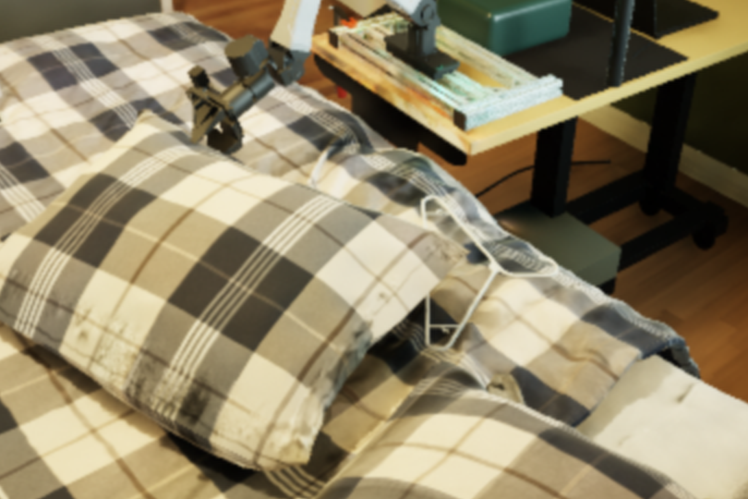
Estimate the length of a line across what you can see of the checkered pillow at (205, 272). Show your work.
Actual span ≈ 41.5 cm
Endpoints: (124, 402), (268, 174)
Span in the image = √((268 − 124)² + (402 − 174)²) = 270 px
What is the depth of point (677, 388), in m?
1.51
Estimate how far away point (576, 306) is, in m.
1.62
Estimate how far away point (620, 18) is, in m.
2.06
